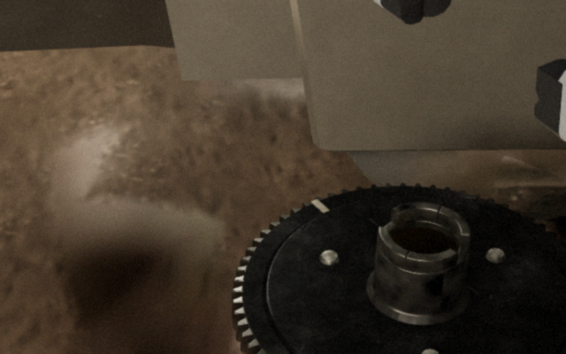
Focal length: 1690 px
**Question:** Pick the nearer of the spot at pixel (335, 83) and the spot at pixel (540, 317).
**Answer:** The spot at pixel (540, 317).

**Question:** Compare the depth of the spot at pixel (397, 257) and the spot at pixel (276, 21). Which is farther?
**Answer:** The spot at pixel (276, 21).

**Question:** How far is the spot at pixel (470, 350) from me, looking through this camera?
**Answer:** About 51.1 centimetres.

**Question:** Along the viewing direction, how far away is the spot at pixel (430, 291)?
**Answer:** About 51.4 centimetres.

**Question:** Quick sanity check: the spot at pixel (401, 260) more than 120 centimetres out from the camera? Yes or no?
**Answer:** No.

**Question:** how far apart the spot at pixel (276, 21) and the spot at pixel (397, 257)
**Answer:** About 16.7 centimetres.

